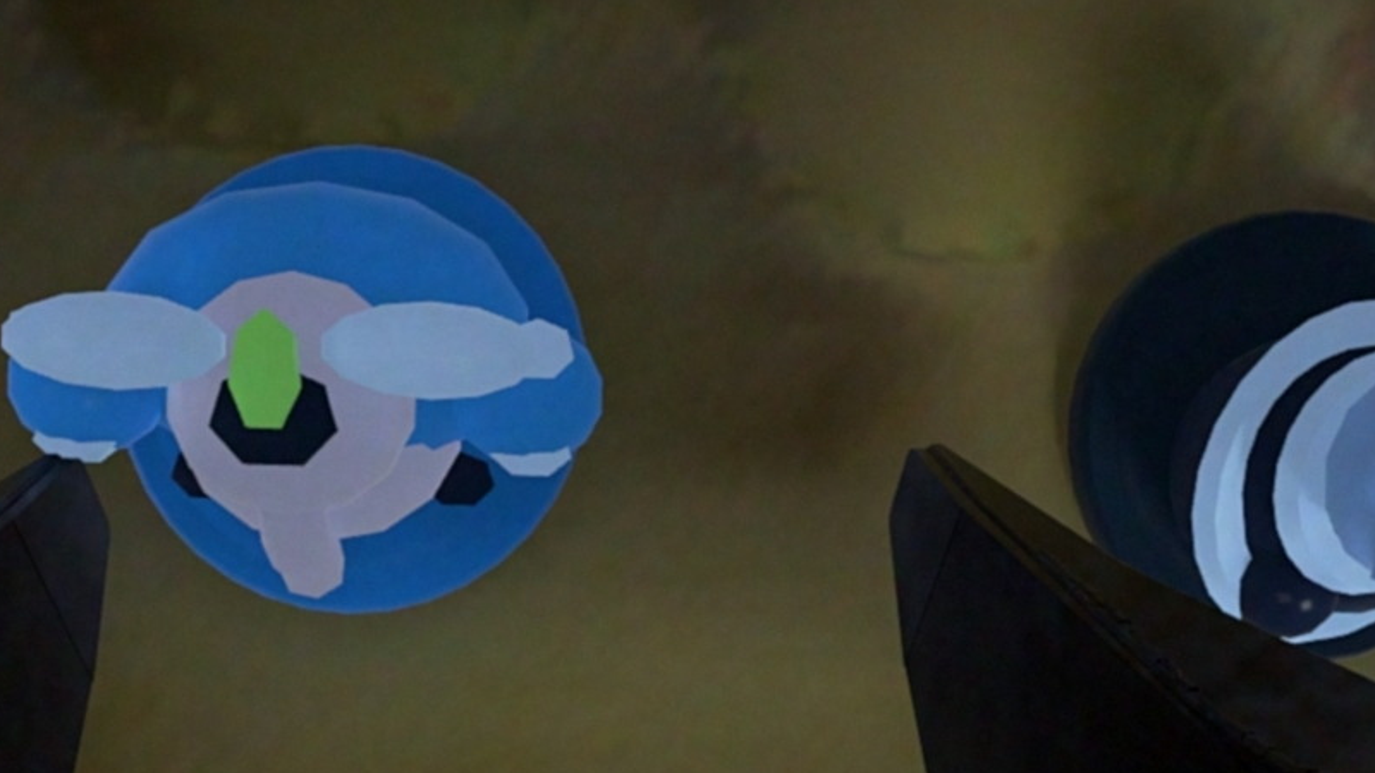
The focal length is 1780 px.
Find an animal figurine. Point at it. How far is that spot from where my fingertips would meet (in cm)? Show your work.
Where the fingertips would meet: at (493, 433), depth ~ 14.4 cm
Animal figurine: at (318, 377), depth ~ 13.4 cm
Ahead = object depth - fingertip depth = 13.4 - 14.4 = -1.0 cm
Right of the fingertips ~ -1.2 cm
Down from the fingertips ~ -0.4 cm
Distance = sqrt(ahead**2 + right**2 + down**2) = sqrt((-1.0)**2 + (-1.2)**2 + (-0.4)**2) = 1.6 cm
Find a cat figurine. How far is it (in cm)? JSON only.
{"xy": [1329, 511], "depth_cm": 14.4}
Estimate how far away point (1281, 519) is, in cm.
15.1
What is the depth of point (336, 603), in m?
0.172
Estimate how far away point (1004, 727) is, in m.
0.121
